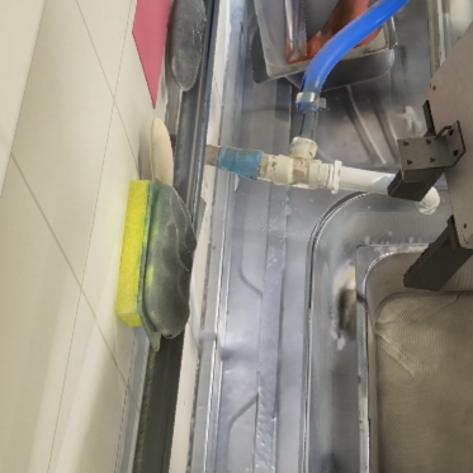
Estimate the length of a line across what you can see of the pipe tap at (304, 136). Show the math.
True size: about 7.6 cm
Endpoints: (296, 186), (309, 107)
Size in pixels = sqrt((309 - 296)^2 + (186 - 107)^2) = 80 px
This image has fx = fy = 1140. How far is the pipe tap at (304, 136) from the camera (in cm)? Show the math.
Distance = focal length * true size / size in pixels = 1140 * 7.6 / 80 = 108.3 cm
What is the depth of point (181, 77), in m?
1.013
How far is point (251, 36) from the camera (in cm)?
137.8
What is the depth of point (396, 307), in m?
1.363
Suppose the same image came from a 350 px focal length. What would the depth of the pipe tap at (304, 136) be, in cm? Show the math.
Distance = focal length * true size / size in pixels = 350 * 7.6 / 80 = 33.2 cm
